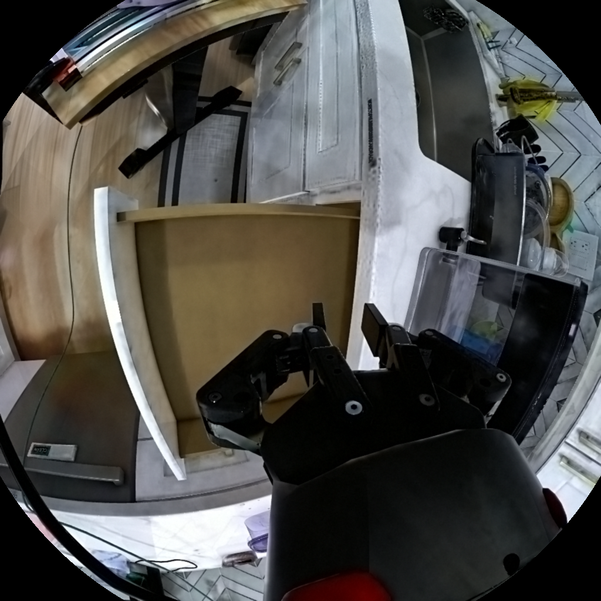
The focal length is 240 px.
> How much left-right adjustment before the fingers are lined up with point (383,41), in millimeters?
100 mm right
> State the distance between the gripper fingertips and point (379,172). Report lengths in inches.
8.5 in
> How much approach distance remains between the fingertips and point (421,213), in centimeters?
19.4 cm
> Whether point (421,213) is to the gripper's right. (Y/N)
Y
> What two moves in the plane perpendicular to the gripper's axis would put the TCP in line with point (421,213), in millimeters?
157 mm right / 77 mm up
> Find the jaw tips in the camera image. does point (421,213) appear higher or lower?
higher
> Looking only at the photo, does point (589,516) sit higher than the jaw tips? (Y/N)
N
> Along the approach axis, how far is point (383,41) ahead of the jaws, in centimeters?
18.1 cm
